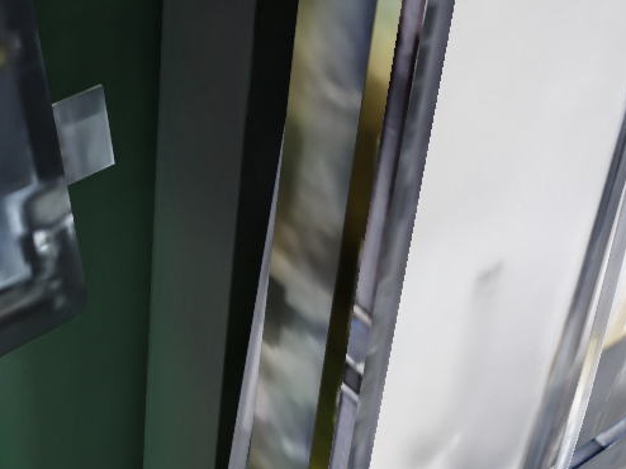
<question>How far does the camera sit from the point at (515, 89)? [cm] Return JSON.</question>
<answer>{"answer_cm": 17.0}</answer>
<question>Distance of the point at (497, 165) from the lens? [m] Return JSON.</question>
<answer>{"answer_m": 0.177}</answer>
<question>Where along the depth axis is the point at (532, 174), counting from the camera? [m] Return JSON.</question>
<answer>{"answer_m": 0.185}</answer>
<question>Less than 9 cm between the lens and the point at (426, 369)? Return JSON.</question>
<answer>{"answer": false}</answer>
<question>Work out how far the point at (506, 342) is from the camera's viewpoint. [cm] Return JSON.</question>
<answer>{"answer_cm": 20.8}</answer>
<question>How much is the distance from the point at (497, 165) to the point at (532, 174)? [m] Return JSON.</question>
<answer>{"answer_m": 0.011}</answer>
